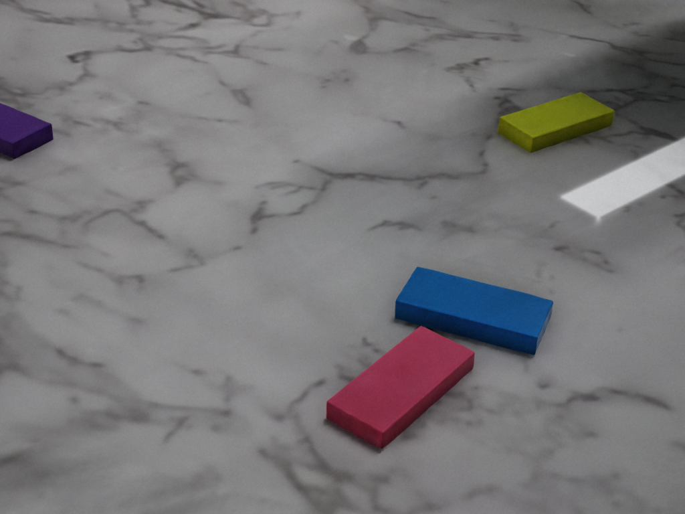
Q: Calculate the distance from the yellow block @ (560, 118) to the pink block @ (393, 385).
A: 173 millimetres.
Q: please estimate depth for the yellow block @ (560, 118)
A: 434 millimetres.
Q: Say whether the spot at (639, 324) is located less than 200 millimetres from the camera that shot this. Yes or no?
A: No.
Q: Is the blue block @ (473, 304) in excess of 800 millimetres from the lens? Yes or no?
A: No.
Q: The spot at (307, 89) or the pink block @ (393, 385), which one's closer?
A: The pink block @ (393, 385).
